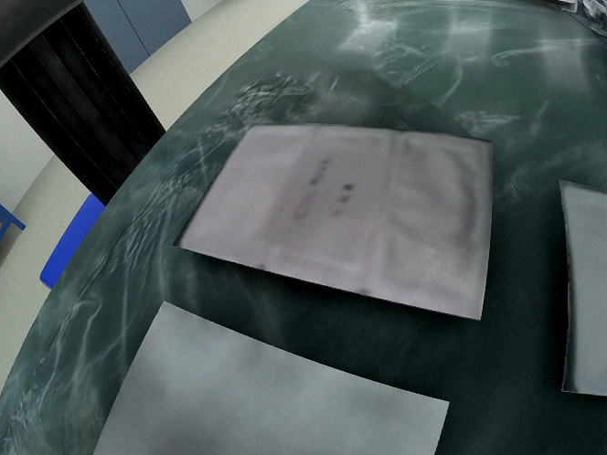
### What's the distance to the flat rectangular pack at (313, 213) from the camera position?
Approx. 0.090 m.

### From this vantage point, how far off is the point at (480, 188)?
Approx. 0.080 m.

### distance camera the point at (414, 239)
Approx. 0.077 m.

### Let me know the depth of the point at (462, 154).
Approx. 0.089 m.

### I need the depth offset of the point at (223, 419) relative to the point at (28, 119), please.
Approx. -0.142 m.

